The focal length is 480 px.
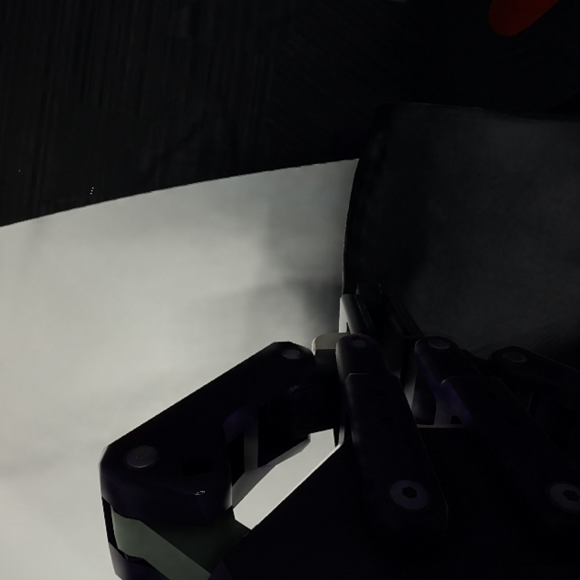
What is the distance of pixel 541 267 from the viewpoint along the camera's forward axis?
0.206 meters

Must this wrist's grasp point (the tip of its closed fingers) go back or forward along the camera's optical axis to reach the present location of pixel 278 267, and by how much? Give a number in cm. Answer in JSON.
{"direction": "forward", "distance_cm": 3.3}

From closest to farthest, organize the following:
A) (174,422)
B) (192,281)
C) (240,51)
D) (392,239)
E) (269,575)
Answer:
(269,575) → (174,422) → (392,239) → (192,281) → (240,51)

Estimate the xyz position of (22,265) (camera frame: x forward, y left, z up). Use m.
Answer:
(0.204, 0.113, 0.010)

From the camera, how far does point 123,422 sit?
0.683 feet

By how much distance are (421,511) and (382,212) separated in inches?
5.20

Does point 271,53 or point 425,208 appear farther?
point 271,53

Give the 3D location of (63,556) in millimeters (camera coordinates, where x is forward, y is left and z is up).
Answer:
(210, 98, -116)

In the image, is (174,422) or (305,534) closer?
(305,534)

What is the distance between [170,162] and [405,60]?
496mm

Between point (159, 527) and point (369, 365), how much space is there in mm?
58

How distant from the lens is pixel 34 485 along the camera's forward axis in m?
0.208

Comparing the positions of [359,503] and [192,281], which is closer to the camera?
[359,503]

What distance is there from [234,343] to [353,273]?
6.5 cm

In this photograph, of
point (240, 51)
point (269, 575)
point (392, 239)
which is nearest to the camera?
point (269, 575)

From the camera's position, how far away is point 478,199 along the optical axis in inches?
7.84

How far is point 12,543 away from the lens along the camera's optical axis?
0.209 m

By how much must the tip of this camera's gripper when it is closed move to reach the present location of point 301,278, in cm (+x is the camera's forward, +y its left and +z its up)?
(3.4, 2.3, 1.5)

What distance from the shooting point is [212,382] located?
108 mm

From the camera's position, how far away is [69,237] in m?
0.204

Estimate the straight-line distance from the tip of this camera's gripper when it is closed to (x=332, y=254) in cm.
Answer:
4.3

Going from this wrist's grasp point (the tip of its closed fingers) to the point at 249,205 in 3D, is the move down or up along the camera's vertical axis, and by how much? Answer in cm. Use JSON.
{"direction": "up", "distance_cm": 4.6}

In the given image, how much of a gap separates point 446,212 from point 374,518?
14.8cm

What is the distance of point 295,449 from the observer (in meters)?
0.124

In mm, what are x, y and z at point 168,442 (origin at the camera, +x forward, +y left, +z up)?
(89, 22, -28)

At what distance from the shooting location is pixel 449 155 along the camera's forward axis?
0.195m

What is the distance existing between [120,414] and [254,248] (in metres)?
0.092
